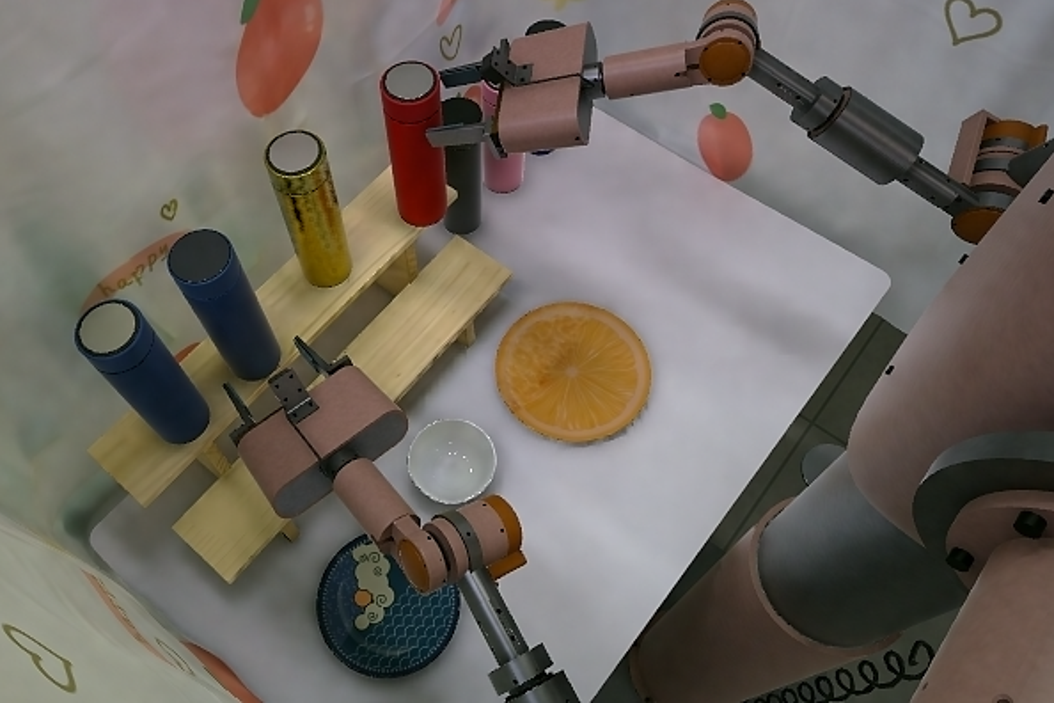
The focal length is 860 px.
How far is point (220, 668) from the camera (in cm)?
98.0
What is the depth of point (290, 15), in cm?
92.7
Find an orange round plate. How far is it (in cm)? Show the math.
Position in the image: (589, 379)
Opposite edges: (495, 371), (651, 371)
Size in the image = 651 − 495 = 156 px
True size ≈ 20.8 cm
Depth = focal length × true size / size in the image = 860 × 20.8 / 156 = 114.7 cm
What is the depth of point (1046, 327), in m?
0.345
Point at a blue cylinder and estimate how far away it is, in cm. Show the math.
Position in the image: (105, 343)
Opposite edges: (87, 309), (140, 362)
Size in the image = √((140 − 87)² + (362 − 309)²) = 75 px
True size ≈ 6.9 cm
Depth = focal length × true size / size in the image = 860 × 6.9 / 75 = 79.1 cm
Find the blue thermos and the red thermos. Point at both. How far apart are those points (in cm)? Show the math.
Blue thermos: pixel (165, 403), depth ≈ 87.1 cm
Red thermos: pixel (426, 165), depth ≈ 98.2 cm
Gap across the image ≈ 37.3 cm
Depth gap = 98.2 − 87.1 = 11.1 cm
Distance = √(gap across the image² + depth gap²) = √(37.3² + 11.1²) = 38.9 cm
